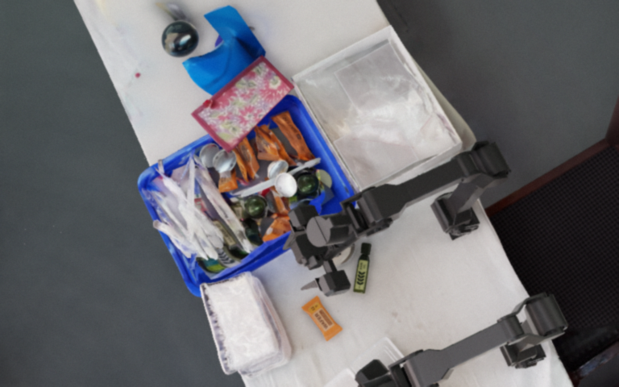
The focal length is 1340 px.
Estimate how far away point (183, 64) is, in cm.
301.8
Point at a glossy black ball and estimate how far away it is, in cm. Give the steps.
Location: (172, 42)
Edge pixels: (166, 53), (193, 25)
Size in the image = √((193 - 166)² + (53 - 25)²) = 39 px
Actual size ≈ 8.8 cm
Distance = focal length × actual size / size in the image = 1340 × 8.8 / 39 = 302.4 cm
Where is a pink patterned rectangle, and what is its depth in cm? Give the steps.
Location: (224, 108)
Edge pixels: (208, 134), (275, 67)
Size in the image = √((275 - 208)² + (134 - 67)²) = 95 px
Actual size ≈ 21.2 cm
Distance = focal length × actual size / size in the image = 1340 × 21.2 / 95 = 299.0 cm
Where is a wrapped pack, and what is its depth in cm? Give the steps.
Location: (236, 311)
Edge pixels: (224, 279), (253, 365)
Size in the image = √((253 - 224)² + (365 - 279)²) = 91 px
Actual size ≈ 18.7 cm
Distance = focal length × actual size / size in the image = 1340 × 18.7 / 91 = 275.4 cm
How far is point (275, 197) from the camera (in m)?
2.97
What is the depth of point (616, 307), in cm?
314.6
